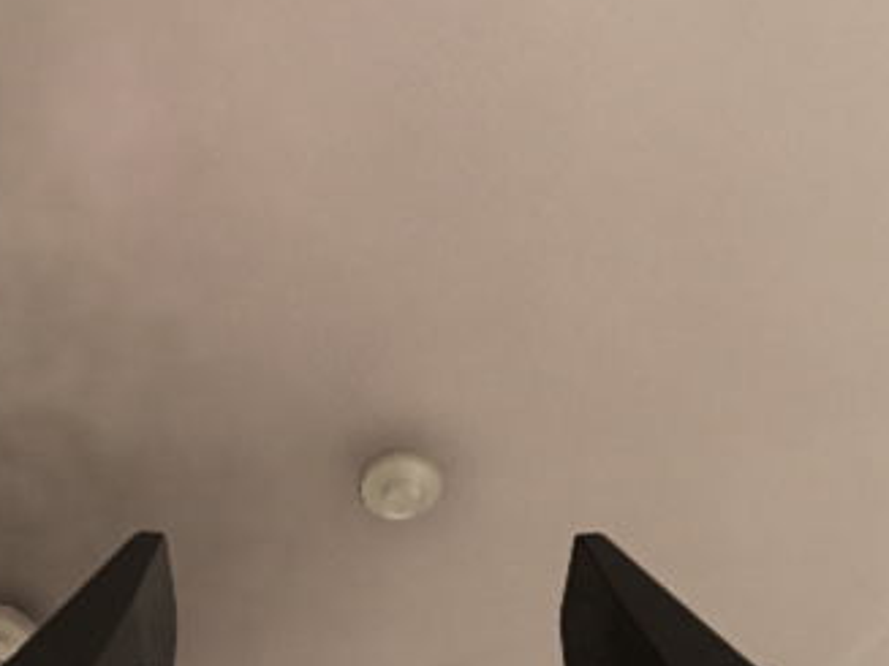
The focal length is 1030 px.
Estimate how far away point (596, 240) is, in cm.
14.6
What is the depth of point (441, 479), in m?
0.162
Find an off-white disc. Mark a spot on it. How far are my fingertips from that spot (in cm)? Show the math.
Where the fingertips would meet: at (370, 578), depth: about 10.4 cm
Off-white disc: at (403, 471), depth: about 15.4 cm
Forward = object depth - fingertip depth = 15.4 - 10.4 = 5.0 cm
Right of the fingertips: about 0.4 cm
Down from the fingertips: about 0.2 cm
Distance = sqrt(forward^2 + right^2 + down^2) = sqrt(5.0^2 + 0.4^2 + 0.2^2) = 5.0 cm
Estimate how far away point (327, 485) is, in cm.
16.2
